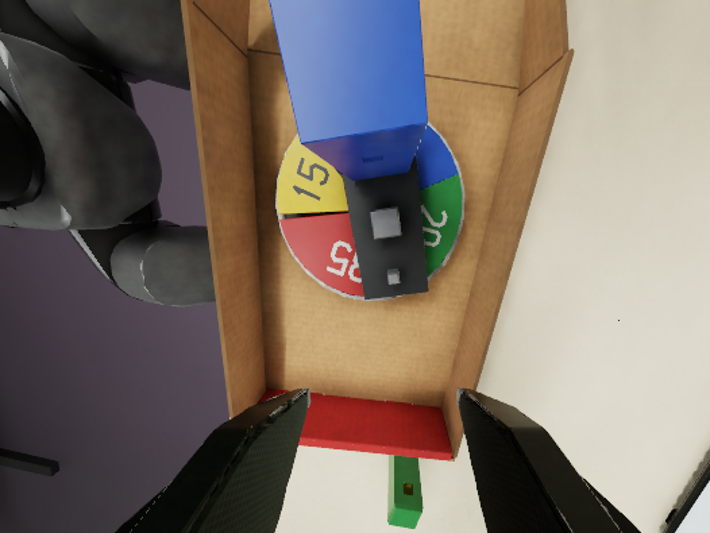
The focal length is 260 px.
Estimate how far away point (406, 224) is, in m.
0.144
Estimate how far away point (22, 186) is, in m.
0.190
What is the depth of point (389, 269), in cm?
15.3
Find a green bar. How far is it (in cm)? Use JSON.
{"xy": [408, 512], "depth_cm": 18.6}
